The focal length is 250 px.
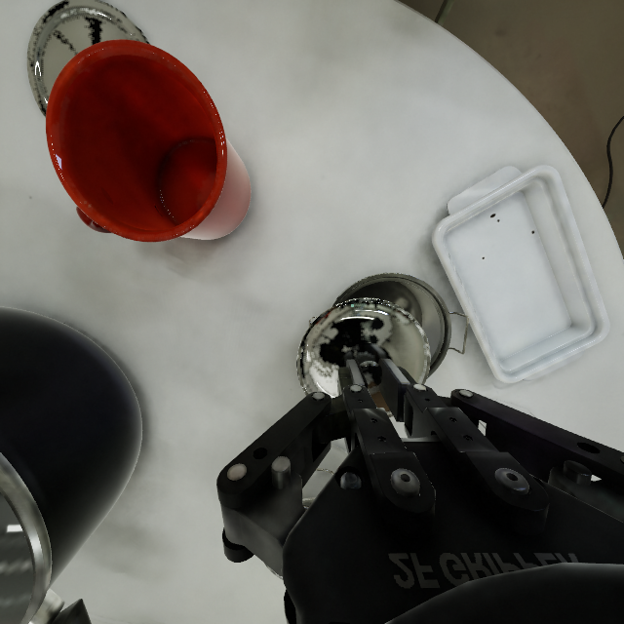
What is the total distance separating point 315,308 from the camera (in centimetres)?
22.7

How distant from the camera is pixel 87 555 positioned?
0.973 feet

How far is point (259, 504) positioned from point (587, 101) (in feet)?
4.608

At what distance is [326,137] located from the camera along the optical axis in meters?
0.196

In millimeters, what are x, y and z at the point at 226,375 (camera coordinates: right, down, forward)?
(-84, 63, 243)

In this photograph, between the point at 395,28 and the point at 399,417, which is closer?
the point at 399,417

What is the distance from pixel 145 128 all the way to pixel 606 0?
1.437 metres

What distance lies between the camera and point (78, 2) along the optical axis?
0.175 meters

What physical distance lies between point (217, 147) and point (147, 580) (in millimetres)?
480

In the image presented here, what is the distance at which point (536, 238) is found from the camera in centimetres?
21.0

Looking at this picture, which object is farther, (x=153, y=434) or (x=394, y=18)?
(x=153, y=434)

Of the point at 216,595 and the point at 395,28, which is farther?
the point at 216,595

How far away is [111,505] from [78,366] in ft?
0.422

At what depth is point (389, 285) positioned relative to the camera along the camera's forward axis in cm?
22.1

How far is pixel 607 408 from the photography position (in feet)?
0.814

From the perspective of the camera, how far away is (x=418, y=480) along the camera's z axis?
0.196ft

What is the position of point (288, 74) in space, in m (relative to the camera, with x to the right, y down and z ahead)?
(-0.018, -0.180, 0.186)
